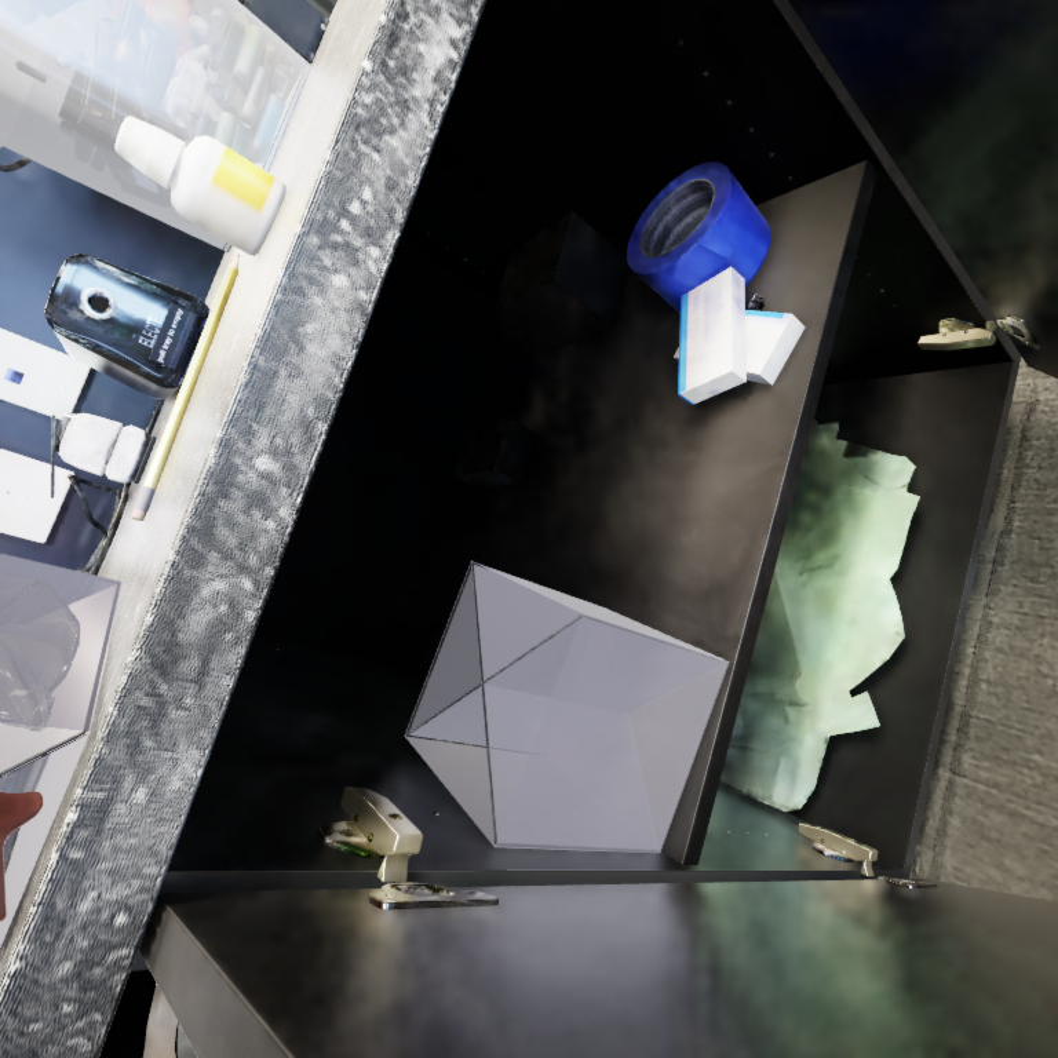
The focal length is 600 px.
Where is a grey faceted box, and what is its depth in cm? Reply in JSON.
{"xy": [554, 722], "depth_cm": 37.4}
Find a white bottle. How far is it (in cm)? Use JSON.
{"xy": [229, 185], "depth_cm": 28.7}
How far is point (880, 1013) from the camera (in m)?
0.184
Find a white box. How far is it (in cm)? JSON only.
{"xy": [785, 329], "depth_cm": 49.2}
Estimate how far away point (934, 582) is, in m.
0.699
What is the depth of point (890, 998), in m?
0.201
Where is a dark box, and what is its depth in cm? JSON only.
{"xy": [546, 289], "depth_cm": 67.6}
